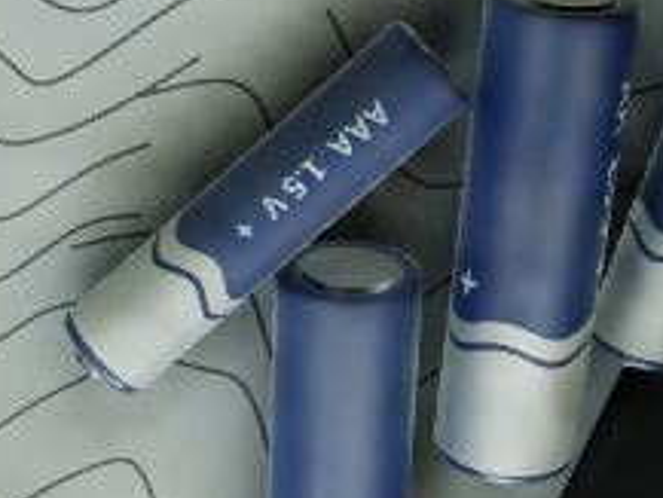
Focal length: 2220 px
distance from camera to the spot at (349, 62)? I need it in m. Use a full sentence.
The spot at (349, 62) sits 0.206 m from the camera.
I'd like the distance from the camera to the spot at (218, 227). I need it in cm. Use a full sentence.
The spot at (218, 227) is at a depth of 20.4 cm.
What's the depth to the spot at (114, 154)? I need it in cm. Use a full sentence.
The spot at (114, 154) lies at roughly 20.9 cm from the camera.
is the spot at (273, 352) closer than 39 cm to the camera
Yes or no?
Yes.
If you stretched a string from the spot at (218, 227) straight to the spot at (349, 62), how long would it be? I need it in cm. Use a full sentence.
distance from the spot at (218, 227) to the spot at (349, 62) is roughly 1.9 cm
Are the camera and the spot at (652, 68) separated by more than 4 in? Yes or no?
Yes.
